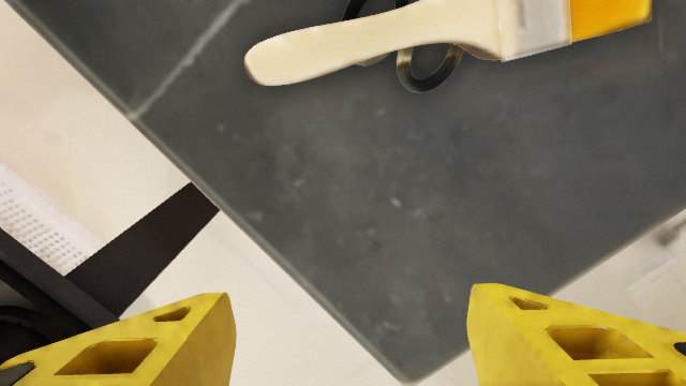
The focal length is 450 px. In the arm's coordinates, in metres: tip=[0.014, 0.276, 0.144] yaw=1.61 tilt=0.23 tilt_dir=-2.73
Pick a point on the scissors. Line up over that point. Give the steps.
Scissors: pixel (451, 56)
Going straight down, the gripper lands at: (370, 156)
Error right in the image ≈ 0.037 m
Error up in the image ≈ 0.047 m
Image right, in the arm's axes = (cos(yaw), sin(yaw)) = (cos(1.61), sin(1.61)) = (-0.039, 0.999)
Image up, in the arm's axes = (-sin(yaw), cos(yaw)) = (-0.999, -0.039)
Move = error right * image right + error up * image up = 0.037 * (-0.039, 0.999) + 0.047 * (-0.999, -0.039) = (-0.048, 0.035) m
Target = tip + move = (0.014, 0.276) + (-0.048, 0.035) = (-0.034, 0.311) m
Length of the move = sqrt((-0.048)^2 + 0.035^2) = 0.059 m
Lined up before the move (within 0.02 m)? 0.059 >= 0.02, so no
